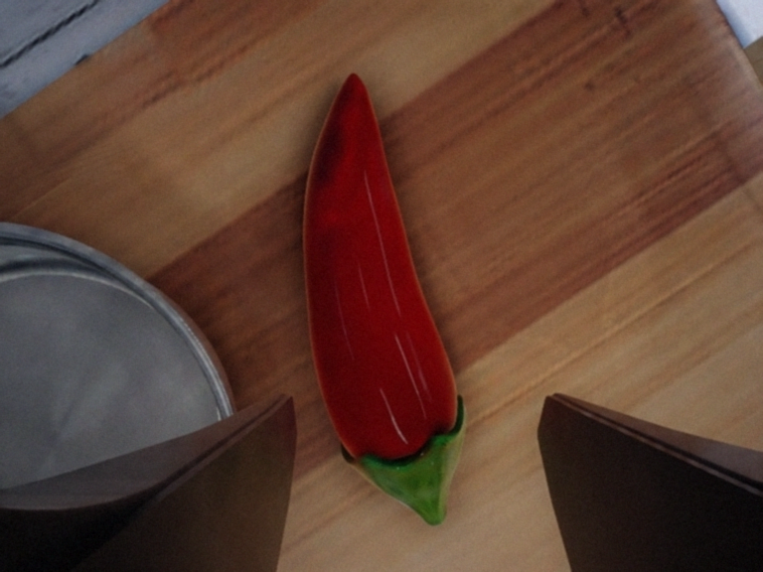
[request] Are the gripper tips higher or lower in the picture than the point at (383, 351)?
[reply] In the picture, the gripper tips appear lower than the point at (383, 351).
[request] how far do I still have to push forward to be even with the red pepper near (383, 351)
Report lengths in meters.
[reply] 0.013 meters ahead.
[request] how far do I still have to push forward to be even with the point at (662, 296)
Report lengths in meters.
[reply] 0.041 meters ahead.
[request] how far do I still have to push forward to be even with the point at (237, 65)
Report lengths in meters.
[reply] 0.072 meters ahead.
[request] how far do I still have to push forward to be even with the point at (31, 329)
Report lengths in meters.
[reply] 0.033 meters ahead.
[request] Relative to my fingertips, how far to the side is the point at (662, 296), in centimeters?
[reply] About 6.0 centimeters to the right, I think.
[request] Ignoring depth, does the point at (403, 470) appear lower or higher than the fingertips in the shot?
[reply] In the shot, the point at (403, 470) appears lower than the fingertips.
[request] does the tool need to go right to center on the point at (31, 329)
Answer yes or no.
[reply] No.
